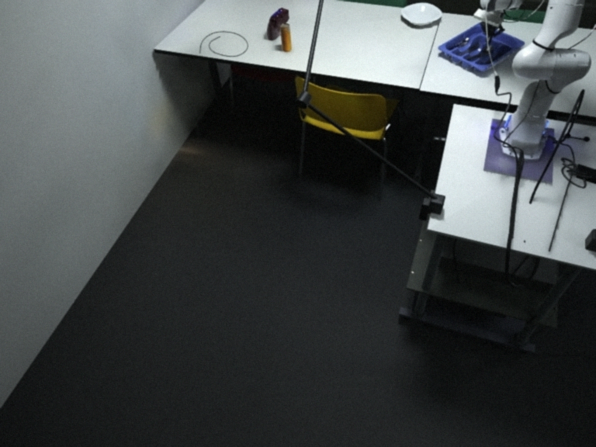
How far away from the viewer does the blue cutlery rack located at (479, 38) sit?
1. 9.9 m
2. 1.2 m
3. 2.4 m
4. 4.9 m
3.
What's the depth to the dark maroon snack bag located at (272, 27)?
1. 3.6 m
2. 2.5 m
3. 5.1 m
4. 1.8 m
2.
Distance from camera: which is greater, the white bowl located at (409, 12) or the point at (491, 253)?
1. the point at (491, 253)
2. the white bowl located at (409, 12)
2.
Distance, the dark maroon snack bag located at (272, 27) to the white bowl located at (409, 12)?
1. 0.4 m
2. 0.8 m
2.
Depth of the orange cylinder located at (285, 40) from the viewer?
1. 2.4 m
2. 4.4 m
1.
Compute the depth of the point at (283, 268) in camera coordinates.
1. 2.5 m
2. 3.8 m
1.
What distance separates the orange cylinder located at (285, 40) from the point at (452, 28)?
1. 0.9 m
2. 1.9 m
1.
